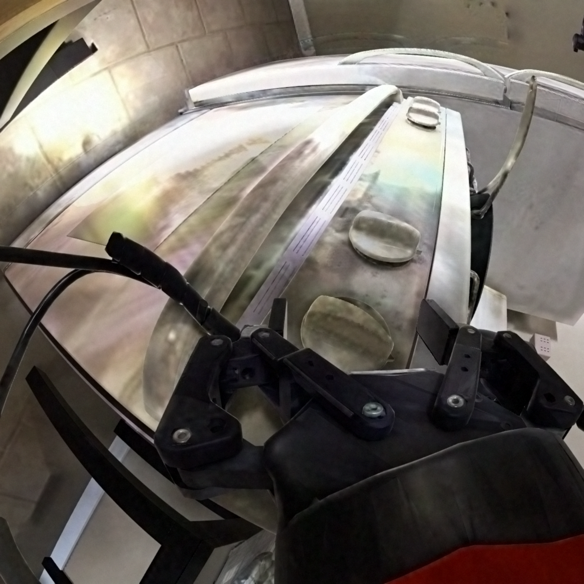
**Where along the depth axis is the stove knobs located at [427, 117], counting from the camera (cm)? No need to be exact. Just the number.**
39

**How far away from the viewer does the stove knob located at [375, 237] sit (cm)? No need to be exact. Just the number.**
21

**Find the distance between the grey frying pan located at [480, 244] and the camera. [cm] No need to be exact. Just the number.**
28

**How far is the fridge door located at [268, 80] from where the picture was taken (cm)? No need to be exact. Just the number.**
67

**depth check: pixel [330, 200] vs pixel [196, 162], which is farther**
pixel [196, 162]

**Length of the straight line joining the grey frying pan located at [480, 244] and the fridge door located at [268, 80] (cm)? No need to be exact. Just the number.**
72

